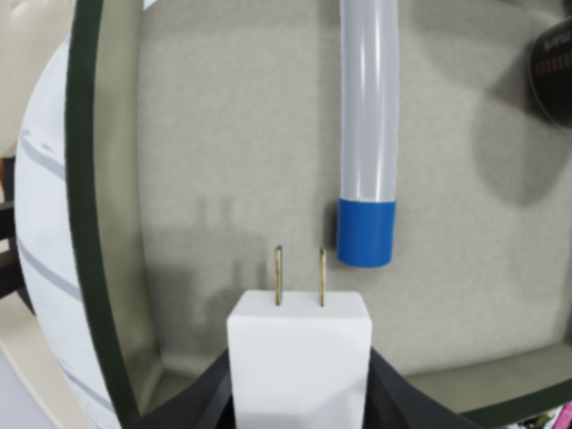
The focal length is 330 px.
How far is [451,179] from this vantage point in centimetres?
15.0

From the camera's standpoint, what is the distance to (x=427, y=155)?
0.149 m

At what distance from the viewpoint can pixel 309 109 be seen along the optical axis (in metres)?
0.147

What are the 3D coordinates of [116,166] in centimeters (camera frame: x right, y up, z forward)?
(-7.6, 2.1, 13.3)

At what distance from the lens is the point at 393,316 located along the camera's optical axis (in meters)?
0.163

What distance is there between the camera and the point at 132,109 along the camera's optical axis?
14.5 centimetres

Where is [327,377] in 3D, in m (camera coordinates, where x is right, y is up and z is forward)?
(0.011, -0.045, 0.084)

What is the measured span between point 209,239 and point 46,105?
129mm

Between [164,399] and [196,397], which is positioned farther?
[164,399]

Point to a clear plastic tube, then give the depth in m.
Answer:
(365, 67), 0.120 m

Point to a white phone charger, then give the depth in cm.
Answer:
[298,406], 8.6 cm

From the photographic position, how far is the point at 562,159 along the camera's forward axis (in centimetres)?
14.5

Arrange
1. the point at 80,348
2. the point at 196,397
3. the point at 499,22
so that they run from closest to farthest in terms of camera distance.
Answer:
the point at 196,397, the point at 499,22, the point at 80,348

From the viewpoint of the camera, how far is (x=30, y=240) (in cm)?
16.6

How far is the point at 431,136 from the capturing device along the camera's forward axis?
0.147 meters

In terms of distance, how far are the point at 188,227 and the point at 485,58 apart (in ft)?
0.584

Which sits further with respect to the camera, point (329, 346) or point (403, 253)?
point (403, 253)

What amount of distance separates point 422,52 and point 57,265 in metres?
0.237

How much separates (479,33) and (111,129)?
18.8cm
